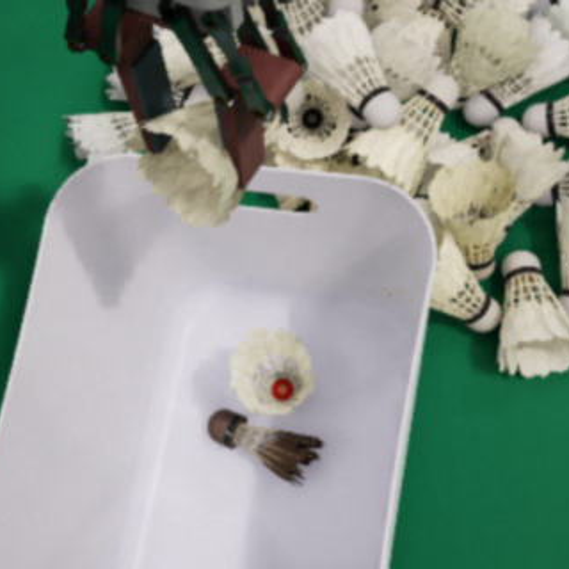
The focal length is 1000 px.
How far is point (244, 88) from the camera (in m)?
0.39
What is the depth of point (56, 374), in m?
0.64
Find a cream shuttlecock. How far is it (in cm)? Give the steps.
Position in the image: (399, 159)
Edge pixels: (378, 172), (433, 75)
Size in pixels = sqrt((433 - 378)^2 + (172 - 75)^2) = 112 px
Real size: about 8.2 cm
Depth = focal length * real size / size in pixels = 1000 * 8.2 / 112 = 73.2 cm
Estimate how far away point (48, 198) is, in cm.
86.0
